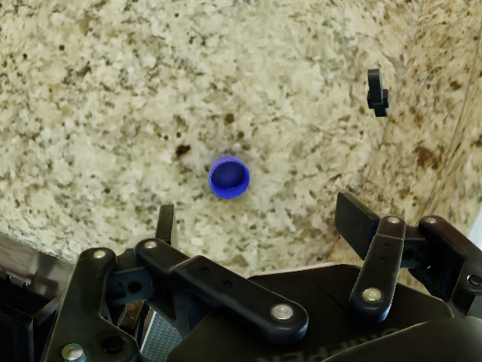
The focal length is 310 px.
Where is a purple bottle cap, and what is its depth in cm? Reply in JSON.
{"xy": [226, 186], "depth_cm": 23.2}
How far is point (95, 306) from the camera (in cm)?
7.5
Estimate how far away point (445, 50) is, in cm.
17.2
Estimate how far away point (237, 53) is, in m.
0.211
